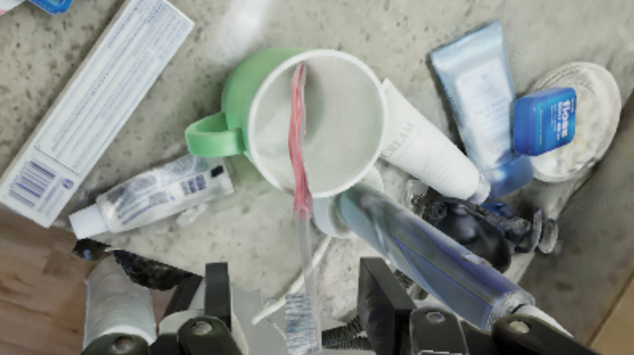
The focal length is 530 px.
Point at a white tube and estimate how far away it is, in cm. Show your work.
Location: (403, 147)
Opposite edges: (399, 167), (436, 128)
Size in pixels = √((436 - 399)² + (167 - 128)²) = 54 px
Real size ≈ 3.5 cm
Distance from the camera = focal length × real size / size in pixels = 530 × 3.5 / 54 = 34.4 cm
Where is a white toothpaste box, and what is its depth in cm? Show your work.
Location: (59, 174)
Opposite edges: (17, 212), (168, 1)
Size in pixels = √((168 - 17)² + (212 - 1)²) = 259 px
Real size ≈ 14.3 cm
Distance from the camera = focal length × real size / size in pixels = 530 × 14.3 / 259 = 29.3 cm
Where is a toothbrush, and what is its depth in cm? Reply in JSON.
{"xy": [300, 315], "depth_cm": 21.9}
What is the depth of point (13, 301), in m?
1.222
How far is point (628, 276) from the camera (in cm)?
37.6
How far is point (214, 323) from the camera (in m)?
0.129
